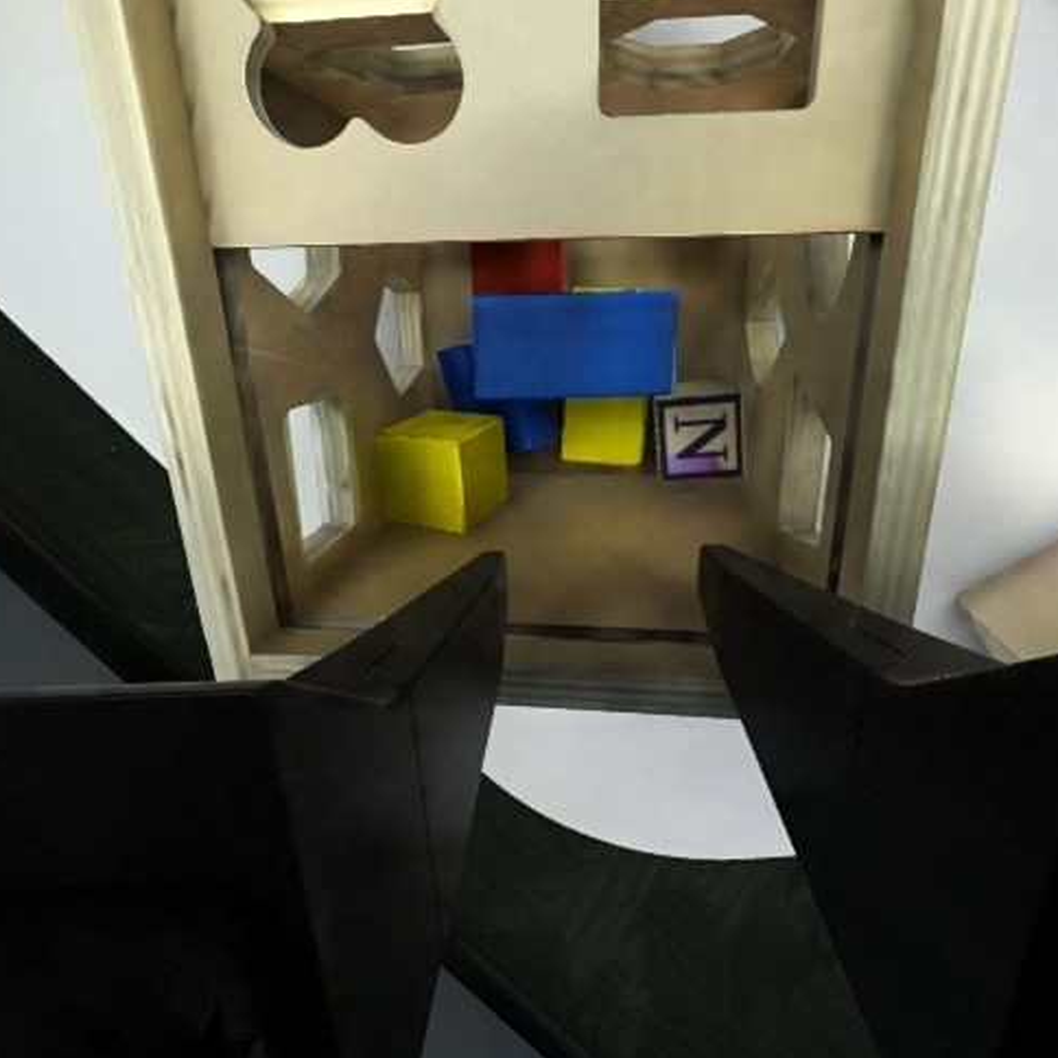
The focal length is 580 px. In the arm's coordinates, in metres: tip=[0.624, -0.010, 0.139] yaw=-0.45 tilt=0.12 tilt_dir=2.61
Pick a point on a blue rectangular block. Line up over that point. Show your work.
Blue rectangular block: pixel (604, 357)
Spot straight below the gripper: (614, 443)
Gap right in the image ≈ -0.002 m
Gap up in the image ≈ 0.034 m
Image right, in the arm's axes = (cos(yaw), sin(yaw)) = (cos(-0.45), sin(-0.45)) = (0.900, -0.435)
Image up, in the arm's axes = (-sin(yaw), cos(yaw)) = (0.435, 0.900)
Move = gap right × image right + gap up × image up = -0.002 × (0.900, -0.435) + 0.034 × (0.435, 0.900) = (0.013, 0.031) m
New position = tip + move = (0.624, -0.010) + (0.013, 0.031) = (0.637, 0.021) m
Length of the move = √(0.013² + 0.031²) = 0.034 m
Lined up before the move (within 0.02 m)? 0.034 ≥ 0.02, so no
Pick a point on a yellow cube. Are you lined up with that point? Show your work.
Yellow cube: pixel (436, 460)
Spot straight below the gripper: (614, 443)
Gap right in the image ≈ -0.051 m
Gap up in the image ≈ 0.005 m, ignoring height (the point only appears below the landing spot because of the viewpoint)
Image right, in the arm's axes = (cos(yaw), sin(yaw)) = (cos(-0.45), sin(-0.45)) = (0.900, -0.435)
Image up, in the arm's axes = (-sin(yaw), cos(yaw)) = (0.435, 0.900)
Move = gap right × image right + gap up × image up = -0.051 × (0.900, -0.435) + 0.005 × (0.435, 0.900) = (-0.044, 0.027) m
New position = tip + move = (0.624, -0.010) + (-0.044, 0.027) = (0.580, 0.017) m
Length of the move = √((-0.044)² + 0.027²) = 0.052 m
Lined up (within 0.02 m)? 0.052 ≥ 0.02, so no
